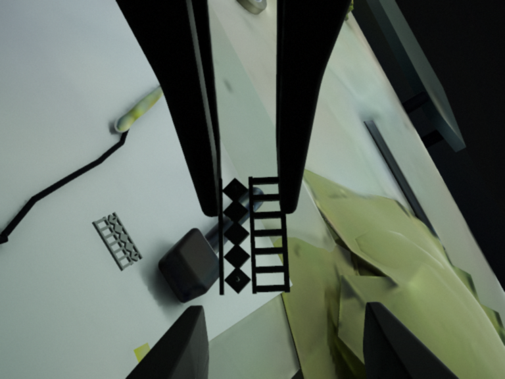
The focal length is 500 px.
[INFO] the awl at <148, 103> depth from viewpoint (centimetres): 31.8
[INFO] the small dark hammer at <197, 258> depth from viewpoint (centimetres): 26.8
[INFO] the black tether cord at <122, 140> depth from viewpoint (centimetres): 29.1
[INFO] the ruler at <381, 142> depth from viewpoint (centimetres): 83.2
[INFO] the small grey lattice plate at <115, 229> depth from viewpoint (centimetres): 25.6
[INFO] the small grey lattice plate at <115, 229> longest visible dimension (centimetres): 2.8
